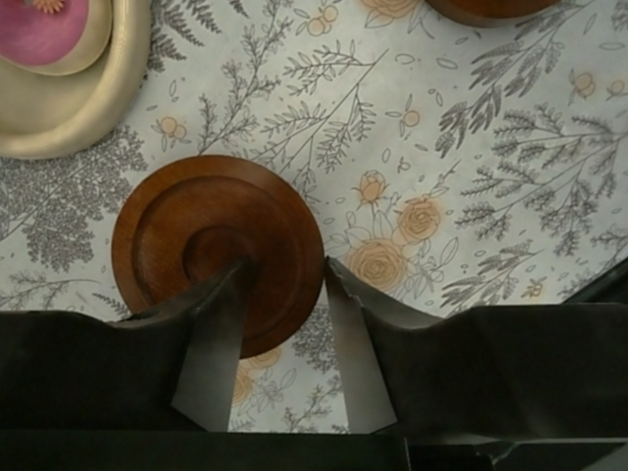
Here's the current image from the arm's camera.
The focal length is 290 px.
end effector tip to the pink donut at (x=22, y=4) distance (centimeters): 18.3
